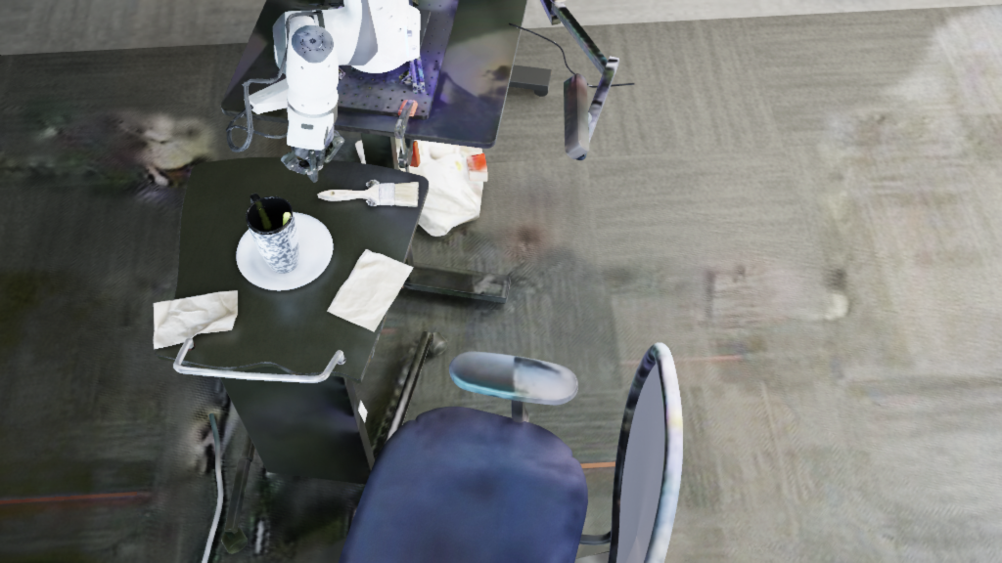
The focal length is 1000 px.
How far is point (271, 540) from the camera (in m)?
2.390
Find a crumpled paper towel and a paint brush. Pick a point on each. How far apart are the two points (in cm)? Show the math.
Crumpled paper towel: pixel (174, 316), depth ~ 192.1 cm
Paint brush: pixel (375, 197), depth ~ 207.4 cm
Gap in the image plane ~ 43.8 cm
Depth gap = 207.4 - 192.1 = 15.3 cm
Total distance = sqrt(gap in the image plane**2 + depth gap**2) = sqrt(43.8**2 + 15.3**2) = 46.4 cm
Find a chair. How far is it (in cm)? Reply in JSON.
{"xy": [521, 467], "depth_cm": 199.9}
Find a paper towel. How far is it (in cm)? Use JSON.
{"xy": [364, 284], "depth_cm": 196.7}
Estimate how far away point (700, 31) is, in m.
3.373
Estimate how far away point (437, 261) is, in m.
2.846
